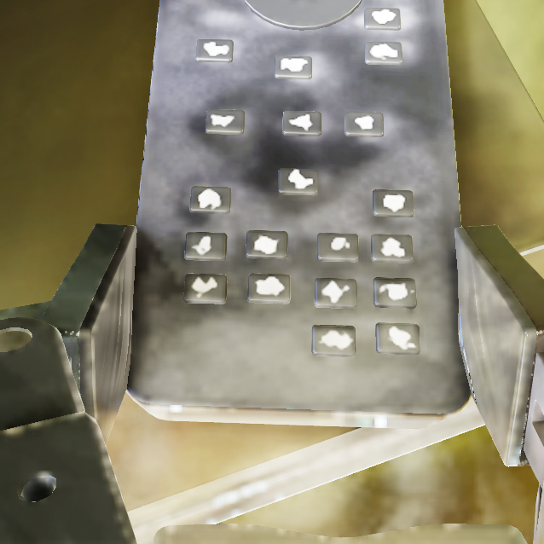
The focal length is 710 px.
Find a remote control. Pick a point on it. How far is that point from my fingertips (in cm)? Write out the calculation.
Where the fingertips would meet: at (293, 263), depth ≈ 13.1 cm
Remote control: at (331, 17), depth ≈ 13.8 cm
Ahead = object depth - fingertip depth = 13.8 - 13.1 = 0.7 cm
Right of the fingertips ≈ 0.8 cm
Down from the fingertips ≈ -4.7 cm
Distance = sqrt(ahead^2 + right^2 + down^2) = sqrt(0.7^2 + 0.8^2 + (-4.7)^2) = 4.8 cm
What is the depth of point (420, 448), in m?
0.162
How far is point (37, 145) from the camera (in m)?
0.182
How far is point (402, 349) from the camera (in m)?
0.114
